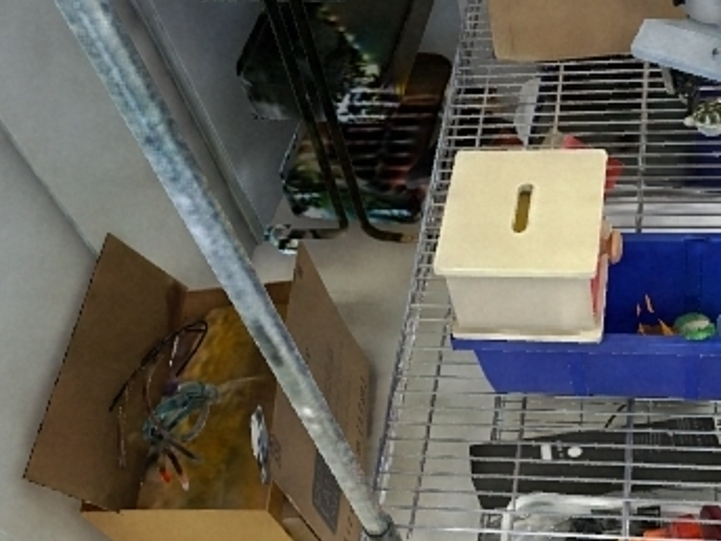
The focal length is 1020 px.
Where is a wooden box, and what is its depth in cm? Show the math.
Position in the image: (506, 256)
Endpoints: (528, 150), (528, 339)
Apparent size = 339 - 150 = 189 px
Actual size ≈ 18.2 cm
Depth = focal length * actual size / apparent size = 1020 * 18.2 / 189 = 98.2 cm
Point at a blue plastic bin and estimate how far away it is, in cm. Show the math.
Position in the image: (596, 368)
Endpoints: (634, 233), (634, 396)
Apparent size = 396 - 233 = 163 px
Actual size ≈ 17.4 cm
Depth = focal length * actual size / apparent size = 1020 * 17.4 / 163 = 108.9 cm
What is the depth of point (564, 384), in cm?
108.7
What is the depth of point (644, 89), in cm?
137.0
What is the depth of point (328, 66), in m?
1.873
